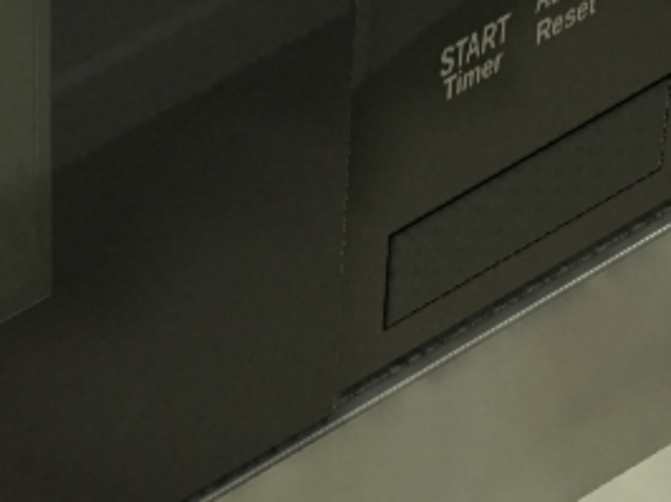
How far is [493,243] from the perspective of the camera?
3.840 feet

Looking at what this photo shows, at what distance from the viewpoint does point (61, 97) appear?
1039 millimetres

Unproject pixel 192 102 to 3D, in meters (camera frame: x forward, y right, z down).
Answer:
(1.066, -0.025, -0.026)

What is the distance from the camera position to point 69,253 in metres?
1.073

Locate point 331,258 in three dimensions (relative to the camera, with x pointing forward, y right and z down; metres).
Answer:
(1.130, -0.001, 0.001)

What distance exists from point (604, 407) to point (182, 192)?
0.593ft

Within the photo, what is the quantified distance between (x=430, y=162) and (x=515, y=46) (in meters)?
0.027

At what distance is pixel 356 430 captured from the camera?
118.1 cm

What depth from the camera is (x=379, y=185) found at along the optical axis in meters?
1.131

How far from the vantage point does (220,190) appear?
1.091 meters

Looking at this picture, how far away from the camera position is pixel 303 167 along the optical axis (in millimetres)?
1103

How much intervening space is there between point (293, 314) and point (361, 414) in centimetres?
4.9

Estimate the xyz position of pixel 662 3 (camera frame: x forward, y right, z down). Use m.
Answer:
(1.153, 0.061, -0.046)

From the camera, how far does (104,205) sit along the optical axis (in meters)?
1.070

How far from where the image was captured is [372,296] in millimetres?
1155
